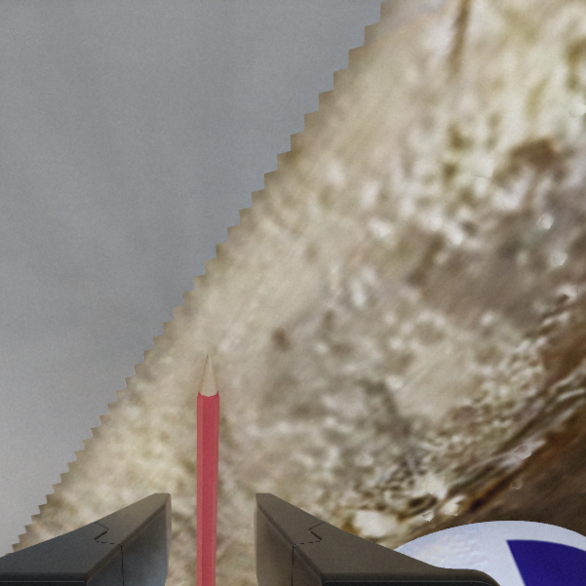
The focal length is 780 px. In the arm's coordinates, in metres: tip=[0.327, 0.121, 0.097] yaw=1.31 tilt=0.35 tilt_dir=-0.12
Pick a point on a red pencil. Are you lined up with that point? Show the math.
Red pencil: at (204, 570)
Going straight down, the gripper lands at: (209, 440)
Offset right in the image ≈ -0.003 m
Offset up in the image ≈ -0.057 m
Image right, in the arm's axes = (cos(yaw), sin(yaw)) = (cos(1.31), sin(1.31)) = (0.258, 0.966)
Image up, in the arm's axes = (-sin(yaw), cos(yaw)) = (-0.966, 0.258)
Move = offset right × image right + offset up × image up = -0.003 × (0.258, 0.966) + (-0.057) × (-0.966, 0.258) = (0.054, -0.018) m
Target = tip + move = (0.327, 0.121) + (0.054, -0.018) = (0.381, 0.103) m
Length of the move = √(0.054² + (-0.018)²) = 0.057 m
Lined up (within 0.02 m)? 0.057 ≥ 0.02, so no
